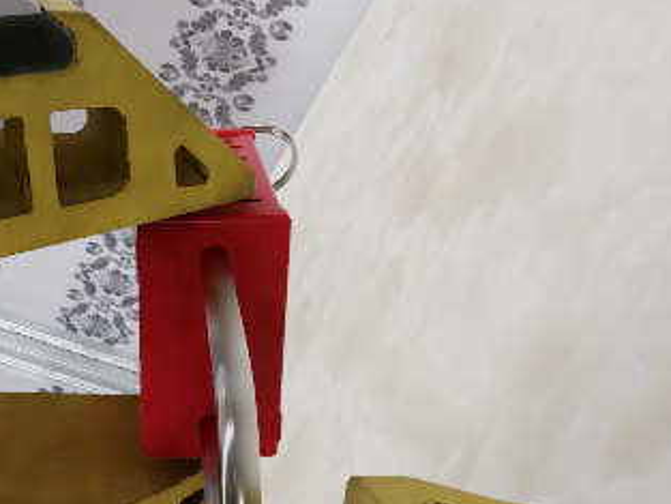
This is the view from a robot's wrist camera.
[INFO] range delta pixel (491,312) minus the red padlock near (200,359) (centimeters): 17.1
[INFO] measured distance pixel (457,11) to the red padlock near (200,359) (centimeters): 31.9
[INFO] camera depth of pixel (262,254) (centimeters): 11.0
